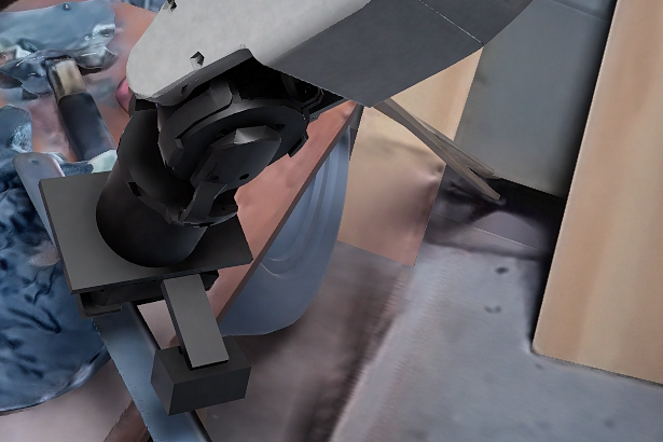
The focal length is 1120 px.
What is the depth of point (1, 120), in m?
0.838
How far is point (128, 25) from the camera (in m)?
1.091
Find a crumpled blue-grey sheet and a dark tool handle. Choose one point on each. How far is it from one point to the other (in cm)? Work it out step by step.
Crumpled blue-grey sheet: at (95, 24), depth ≈ 106.7 cm
Dark tool handle: at (59, 73), depth ≈ 97.6 cm
Offset across the image ≈ 6.1 cm
Depth offset = 106.7 - 97.6 = 9.1 cm
Total distance = √(offset across the image² + depth offset²) = √(6.1² + 9.1²) = 11.0 cm
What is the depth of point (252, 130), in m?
0.471
